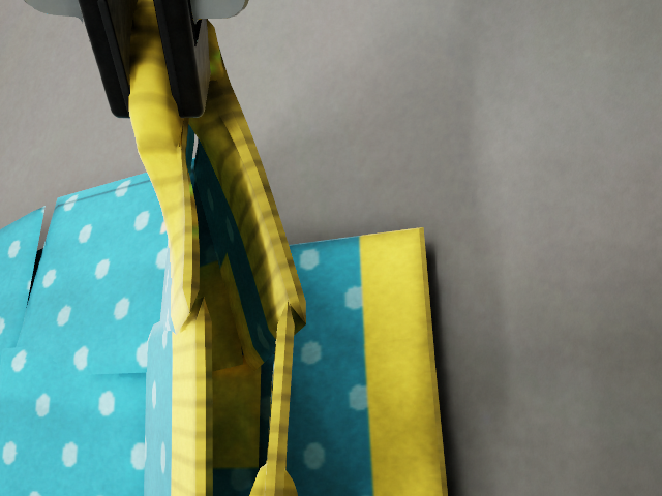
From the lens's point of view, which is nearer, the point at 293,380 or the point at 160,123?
the point at 160,123

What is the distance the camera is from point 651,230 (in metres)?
0.219

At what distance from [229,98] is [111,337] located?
0.117 meters

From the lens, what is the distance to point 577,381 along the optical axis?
21.4 cm

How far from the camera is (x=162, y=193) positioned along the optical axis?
0.171 m

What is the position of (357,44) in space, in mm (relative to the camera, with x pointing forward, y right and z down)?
(294, 11, -88)

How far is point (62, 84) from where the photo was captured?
0.373 metres

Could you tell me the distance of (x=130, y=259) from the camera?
0.262 metres

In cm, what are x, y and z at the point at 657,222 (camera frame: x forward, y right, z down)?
(21.9, 10.5, -0.8)

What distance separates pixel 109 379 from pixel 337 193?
11.2 centimetres

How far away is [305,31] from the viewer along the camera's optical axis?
309 mm

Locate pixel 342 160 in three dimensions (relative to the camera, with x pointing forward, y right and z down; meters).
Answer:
(0.278, 0.005, -0.036)

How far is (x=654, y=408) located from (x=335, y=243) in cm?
11.9

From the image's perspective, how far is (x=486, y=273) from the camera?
23.7 cm

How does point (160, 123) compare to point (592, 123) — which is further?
point (592, 123)

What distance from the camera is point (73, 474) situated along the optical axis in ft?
0.815

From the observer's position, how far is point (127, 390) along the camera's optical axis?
0.797 ft

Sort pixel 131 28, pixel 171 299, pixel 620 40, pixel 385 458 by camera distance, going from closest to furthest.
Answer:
pixel 131 28, pixel 171 299, pixel 385 458, pixel 620 40

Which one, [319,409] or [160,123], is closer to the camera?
[160,123]

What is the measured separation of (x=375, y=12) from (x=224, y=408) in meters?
0.177

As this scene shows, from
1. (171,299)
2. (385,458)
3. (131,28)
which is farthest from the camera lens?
(385,458)

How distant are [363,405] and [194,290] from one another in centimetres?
9.3

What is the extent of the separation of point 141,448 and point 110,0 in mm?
154
